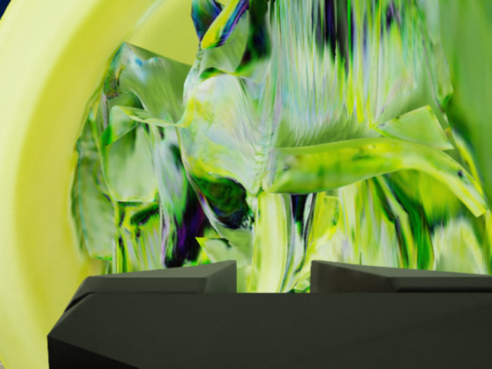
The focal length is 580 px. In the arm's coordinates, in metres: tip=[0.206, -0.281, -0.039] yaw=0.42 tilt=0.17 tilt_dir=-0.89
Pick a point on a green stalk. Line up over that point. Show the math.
Green stalk: at (273, 236)
Going straight down, the gripper lands at: (268, 252)
Error right in the picture ≈ 0.001 m
Error up in the picture ≈ 0.005 m
Picture right, in the arm's axes = (cos(yaw), sin(yaw)) = (cos(0.42), sin(0.42)) = (0.913, 0.408)
Picture up, in the arm's axes = (-sin(yaw), cos(yaw)) = (-0.408, 0.913)
Move = error right * picture right + error up * picture up = 0.001 * (0.913, 0.408) + 0.005 * (-0.408, 0.913) = (-0.001, 0.005) m
New position = tip + move = (0.206, -0.281) + (-0.001, 0.005) = (0.205, -0.276) m
Distance to move = sqrt((-0.001)^2 + 0.005^2) = 0.005 m
Lined up before the move (within 0.02 m)? 0.005 < 0.02, so yes
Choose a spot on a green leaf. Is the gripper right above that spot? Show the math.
Green leaf: at (215, 250)
Going straight down, the gripper lands at: (268, 252)
Error right in the picture ≈ -0.017 m
Error up in the picture ≈ -0.006 m
Picture right, in the arm's axes = (cos(yaw), sin(yaw)) = (cos(0.42), sin(0.42)) = (0.913, 0.408)
Picture up, in the arm's axes = (-sin(yaw), cos(yaw)) = (-0.408, 0.913)
Move = error right * picture right + error up * picture up = -0.017 * (0.913, 0.408) + (-0.006) * (-0.408, 0.913) = (-0.013, -0.012) m
New position = tip + move = (0.206, -0.281) + (-0.013, -0.012) = (0.193, -0.293) m
Distance to move = sqrt((-0.013)^2 + (-0.012)^2) = 0.018 m
Lined up (within 0.02 m)? 0.018 < 0.02, so yes
